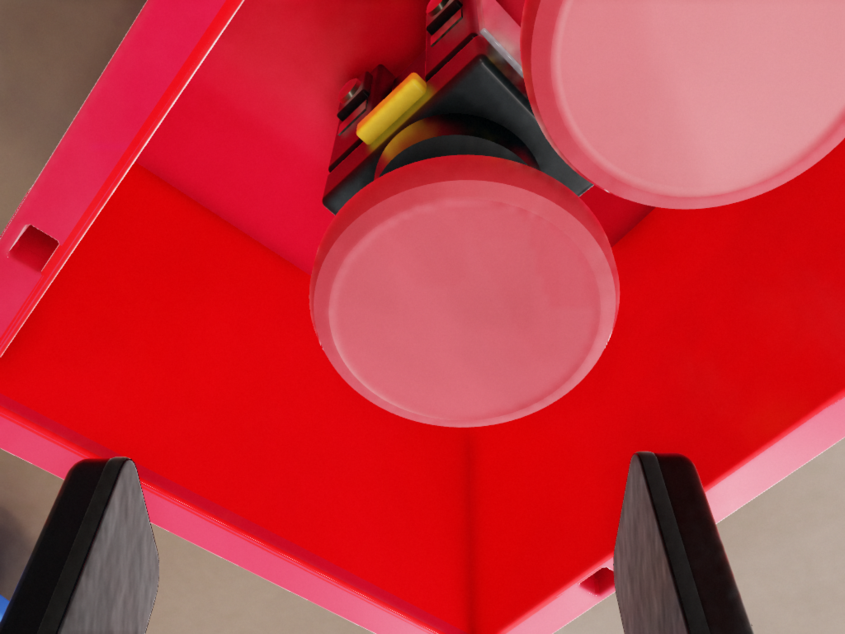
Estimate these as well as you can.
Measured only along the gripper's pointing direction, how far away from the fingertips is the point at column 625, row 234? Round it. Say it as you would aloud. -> nine centimetres
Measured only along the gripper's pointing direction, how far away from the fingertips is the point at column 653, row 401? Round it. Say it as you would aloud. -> four centimetres
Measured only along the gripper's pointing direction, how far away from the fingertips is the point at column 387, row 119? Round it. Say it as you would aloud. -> five centimetres
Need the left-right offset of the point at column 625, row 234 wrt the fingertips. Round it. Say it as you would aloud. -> five centimetres to the right
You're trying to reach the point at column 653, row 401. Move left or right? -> right
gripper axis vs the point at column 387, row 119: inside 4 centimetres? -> yes
